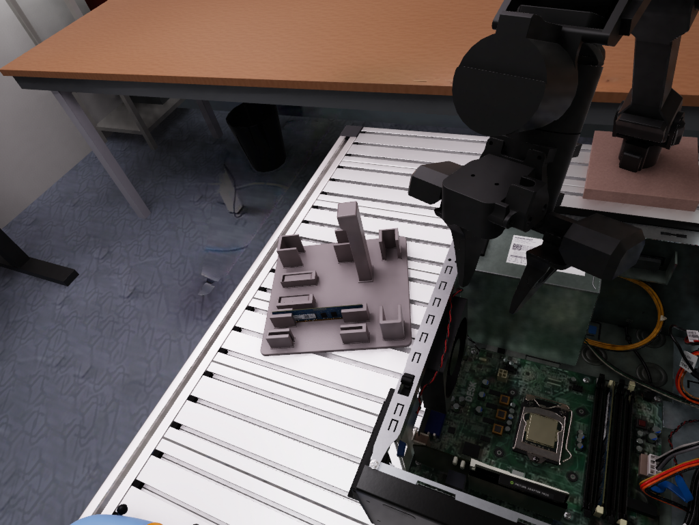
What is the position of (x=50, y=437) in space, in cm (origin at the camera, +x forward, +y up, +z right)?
(157.1, -57.2, -98.1)

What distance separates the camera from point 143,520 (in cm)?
53.5

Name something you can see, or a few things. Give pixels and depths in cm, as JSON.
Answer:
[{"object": "ram", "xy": [304, 314], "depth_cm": 69.7}, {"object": "processor chip", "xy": [536, 426], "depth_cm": 53.2}]

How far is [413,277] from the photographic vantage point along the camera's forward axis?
0.74m

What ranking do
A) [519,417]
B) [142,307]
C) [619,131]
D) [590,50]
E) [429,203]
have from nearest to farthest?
[590,50] < [429,203] < [519,417] < [619,131] < [142,307]

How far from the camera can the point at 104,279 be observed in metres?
2.03

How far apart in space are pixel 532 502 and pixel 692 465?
0.492ft

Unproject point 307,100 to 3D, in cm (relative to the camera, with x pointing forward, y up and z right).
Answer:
(134.6, 45.4, -11.8)

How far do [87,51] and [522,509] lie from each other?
1968 mm

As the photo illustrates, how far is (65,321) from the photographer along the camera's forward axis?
6.269 feet

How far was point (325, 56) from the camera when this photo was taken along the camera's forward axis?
4.435ft

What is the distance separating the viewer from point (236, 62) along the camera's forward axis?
56.53 inches

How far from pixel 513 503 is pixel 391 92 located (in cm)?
98.8

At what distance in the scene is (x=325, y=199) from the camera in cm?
90.1

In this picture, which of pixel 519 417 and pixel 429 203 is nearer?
pixel 429 203

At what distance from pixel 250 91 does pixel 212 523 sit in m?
1.17

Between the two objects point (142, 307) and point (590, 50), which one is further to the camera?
point (142, 307)

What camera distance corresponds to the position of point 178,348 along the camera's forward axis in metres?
1.72
